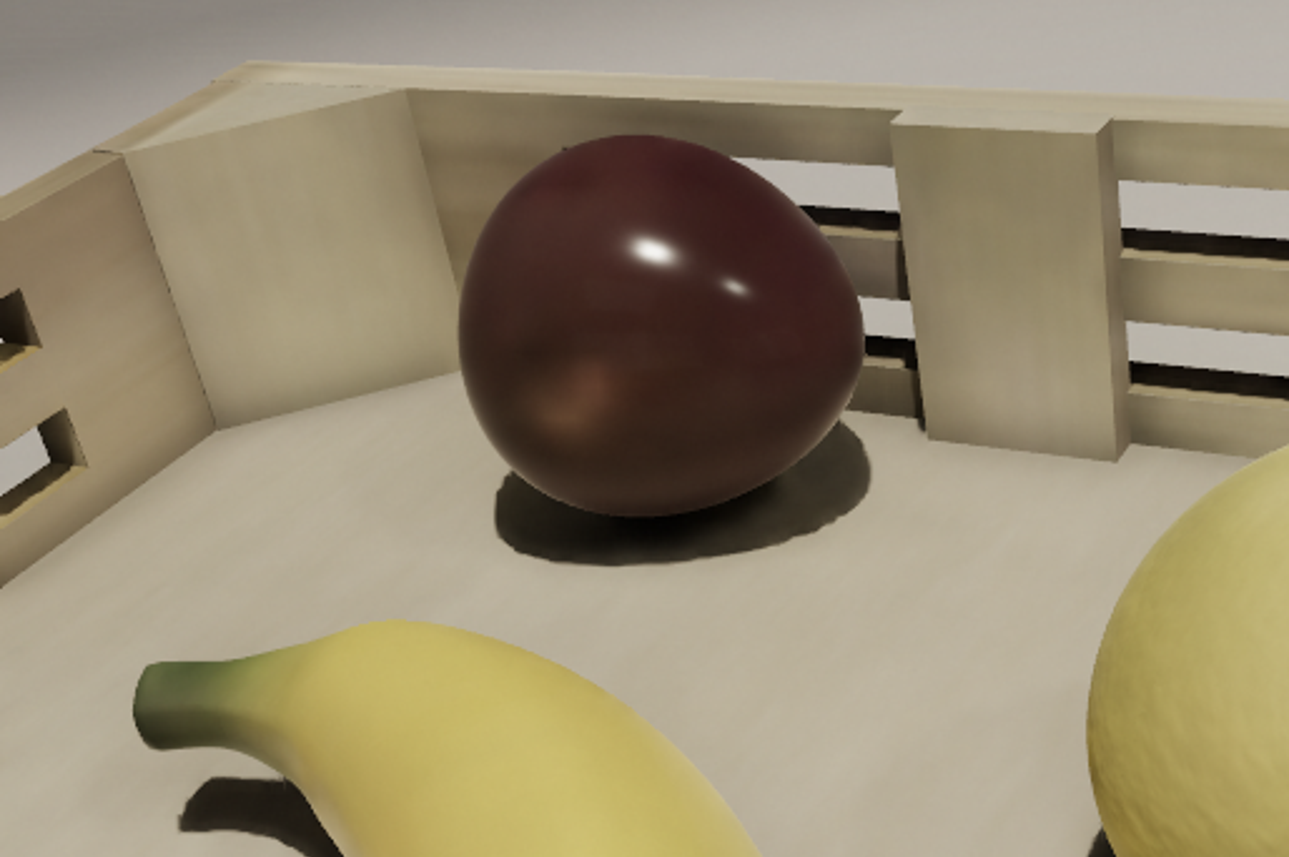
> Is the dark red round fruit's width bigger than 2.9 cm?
yep
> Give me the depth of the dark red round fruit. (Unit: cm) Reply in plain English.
The distance between the lens and the dark red round fruit is 25.5 cm.
